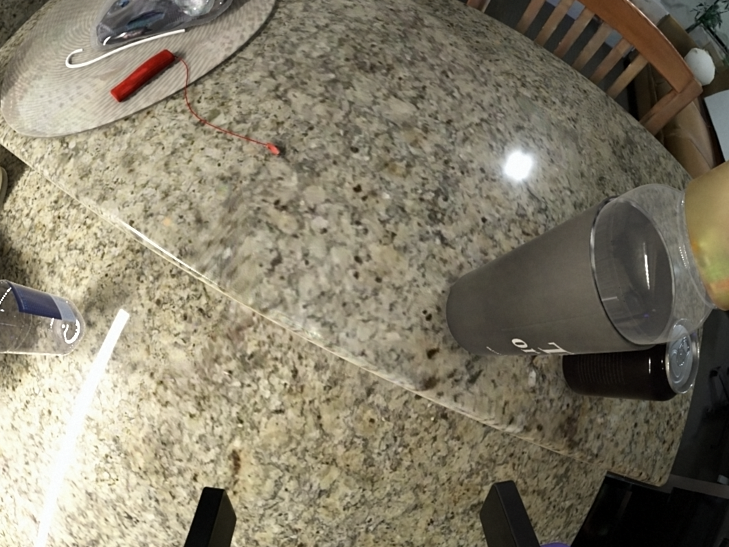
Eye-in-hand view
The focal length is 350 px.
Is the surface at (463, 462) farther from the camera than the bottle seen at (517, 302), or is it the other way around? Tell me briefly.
It's the surface at (463, 462).
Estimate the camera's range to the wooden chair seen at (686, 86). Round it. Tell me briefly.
Looks like 0.38 m.
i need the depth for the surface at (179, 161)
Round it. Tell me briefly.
Roughly 0.27 m.
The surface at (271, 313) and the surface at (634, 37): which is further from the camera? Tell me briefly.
the surface at (634, 37)
